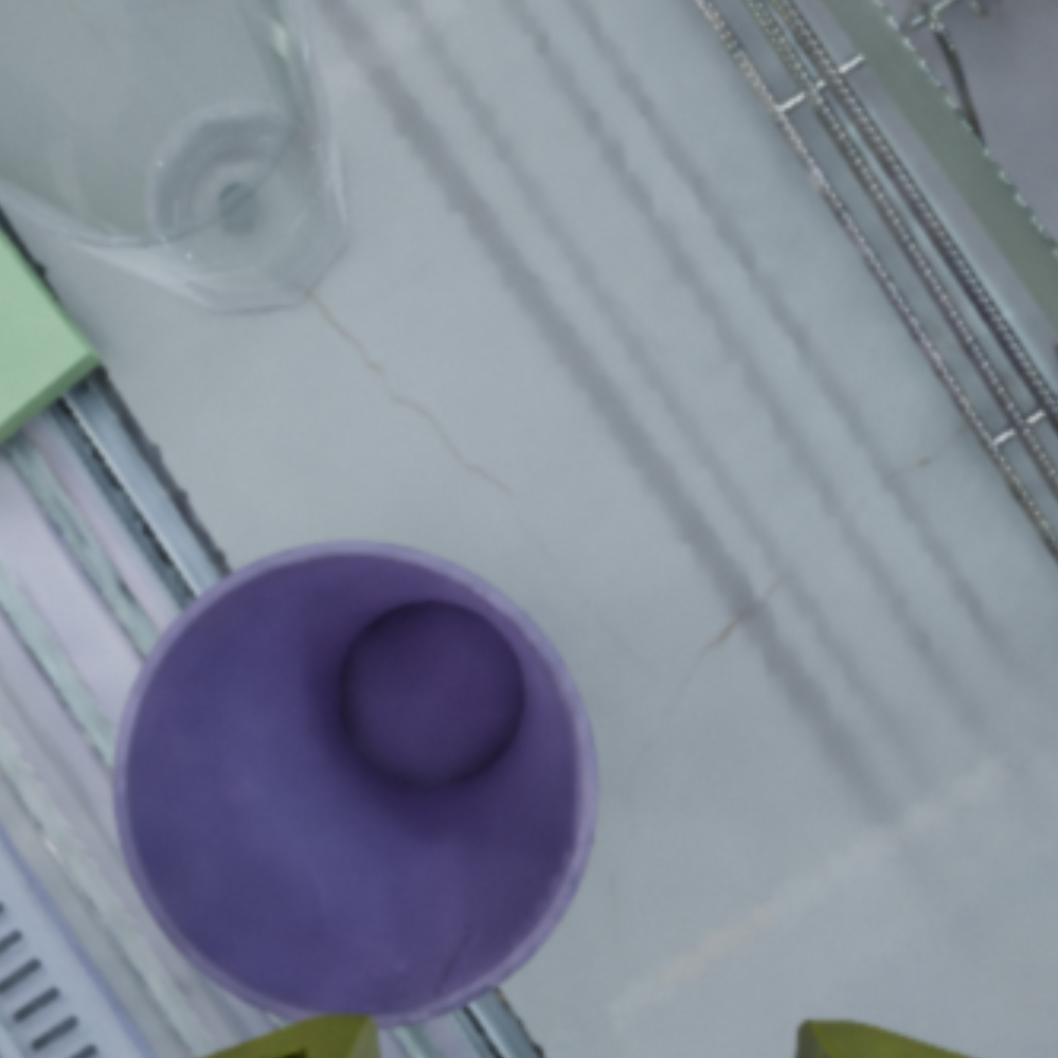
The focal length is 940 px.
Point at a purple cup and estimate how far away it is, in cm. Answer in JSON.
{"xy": [341, 783], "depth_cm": 26.7}
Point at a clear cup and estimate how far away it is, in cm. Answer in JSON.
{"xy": [201, 23], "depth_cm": 25.0}
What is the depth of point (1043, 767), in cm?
28.5
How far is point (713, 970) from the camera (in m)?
0.29
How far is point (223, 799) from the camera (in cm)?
20.6
